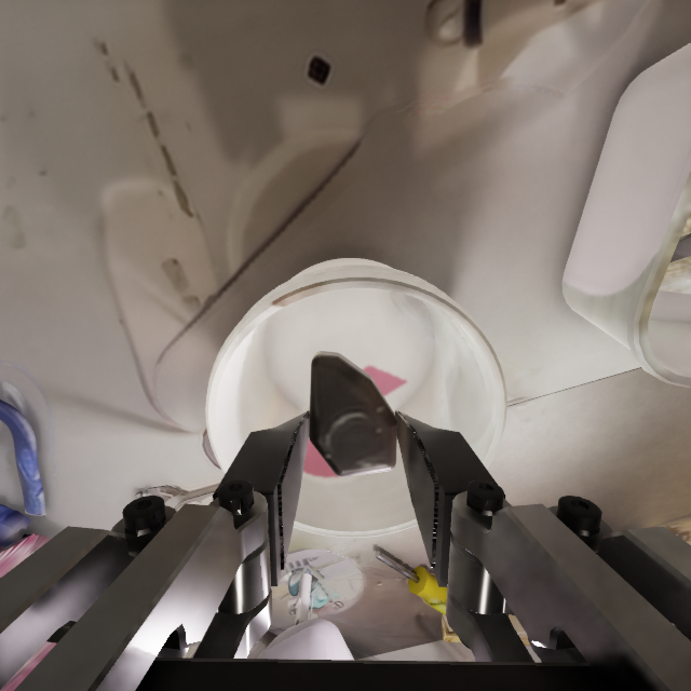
Is the blue fabric straps at (25, 460) higher or lower than the gripper's aim point in the wrist camera, and by what distance? A rough figure will do. -> Down: 5 cm.
Please say if the blue fabric straps at (25, 460) is on the left or right of the tool. -> Left.
How far in front of the end effector tip, along its axis, is the blue fabric straps at (25, 460)? A rough figure will do. -> 6 cm.
